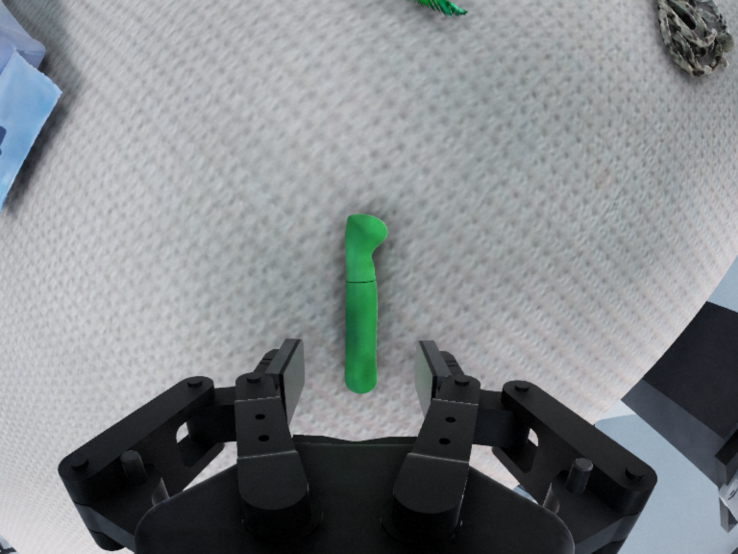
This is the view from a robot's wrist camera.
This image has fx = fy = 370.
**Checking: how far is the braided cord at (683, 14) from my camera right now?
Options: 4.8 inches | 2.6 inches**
4.8 inches

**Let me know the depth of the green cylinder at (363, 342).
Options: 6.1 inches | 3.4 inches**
6.1 inches

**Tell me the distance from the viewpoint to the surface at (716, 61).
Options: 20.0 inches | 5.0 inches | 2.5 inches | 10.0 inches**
5.0 inches

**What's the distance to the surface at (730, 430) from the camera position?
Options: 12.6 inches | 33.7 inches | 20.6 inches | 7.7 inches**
7.7 inches

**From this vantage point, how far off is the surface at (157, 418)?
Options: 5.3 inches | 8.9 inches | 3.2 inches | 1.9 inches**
3.2 inches

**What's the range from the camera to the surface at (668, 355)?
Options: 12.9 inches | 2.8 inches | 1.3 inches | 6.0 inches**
12.9 inches

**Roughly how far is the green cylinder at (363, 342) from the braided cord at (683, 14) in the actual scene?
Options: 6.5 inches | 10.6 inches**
10.6 inches

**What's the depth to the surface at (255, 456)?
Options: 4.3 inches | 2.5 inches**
2.5 inches

